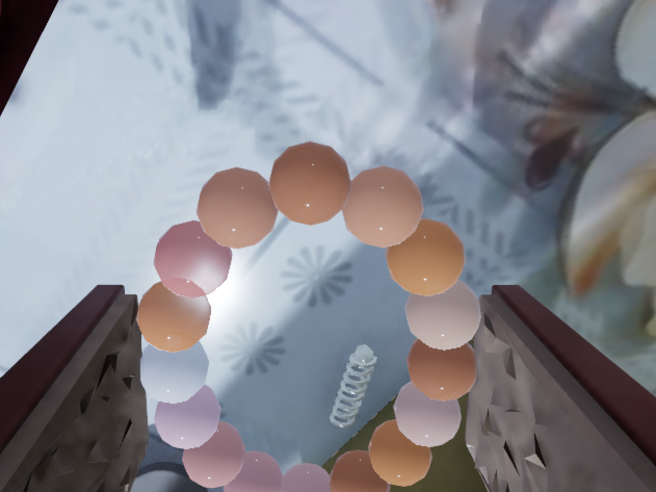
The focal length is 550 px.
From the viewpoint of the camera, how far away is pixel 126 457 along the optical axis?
2.52 inches

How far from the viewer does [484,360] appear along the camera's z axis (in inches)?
2.72

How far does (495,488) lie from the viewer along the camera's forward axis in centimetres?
6.6

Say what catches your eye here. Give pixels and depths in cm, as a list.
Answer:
- pastel bead bracelet [436, 357]: 7.0 cm
- small white spiral coil [363, 351]: 12.6 cm

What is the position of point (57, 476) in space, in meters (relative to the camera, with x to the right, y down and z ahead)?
(-0.022, 0.019, 0.044)

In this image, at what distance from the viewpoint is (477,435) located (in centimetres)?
7.2

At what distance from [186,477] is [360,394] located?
0.05m

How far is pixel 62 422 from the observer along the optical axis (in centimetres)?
4.5

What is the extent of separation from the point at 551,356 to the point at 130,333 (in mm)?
47

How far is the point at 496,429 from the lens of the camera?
0.07 meters

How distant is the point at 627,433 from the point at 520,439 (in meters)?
0.01

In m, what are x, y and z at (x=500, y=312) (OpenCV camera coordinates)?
(0.020, 0.008, 0.066)

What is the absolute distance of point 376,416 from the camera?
0.14 meters

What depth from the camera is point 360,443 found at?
0.14 meters
